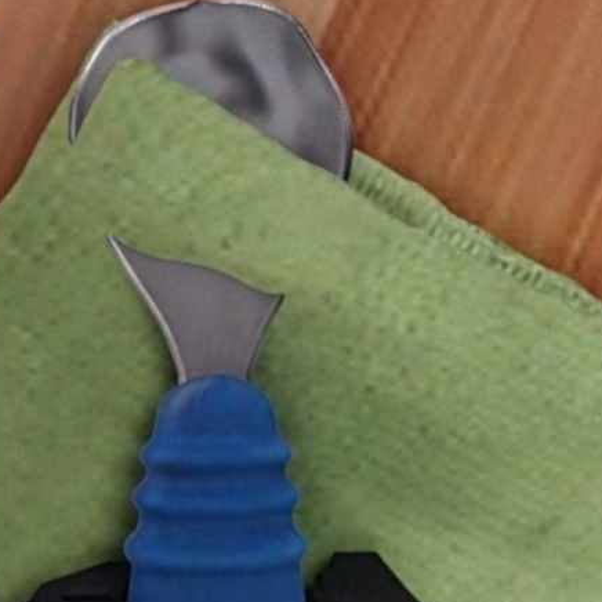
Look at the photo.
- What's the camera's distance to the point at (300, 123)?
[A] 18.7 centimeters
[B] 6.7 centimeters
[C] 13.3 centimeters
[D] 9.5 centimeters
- B
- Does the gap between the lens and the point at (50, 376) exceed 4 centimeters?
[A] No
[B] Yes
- B
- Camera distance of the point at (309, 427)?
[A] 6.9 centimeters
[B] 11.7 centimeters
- A
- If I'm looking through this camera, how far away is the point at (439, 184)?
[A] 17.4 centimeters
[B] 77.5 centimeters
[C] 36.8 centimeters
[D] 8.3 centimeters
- D
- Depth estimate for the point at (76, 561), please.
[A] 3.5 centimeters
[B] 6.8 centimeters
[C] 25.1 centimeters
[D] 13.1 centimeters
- B
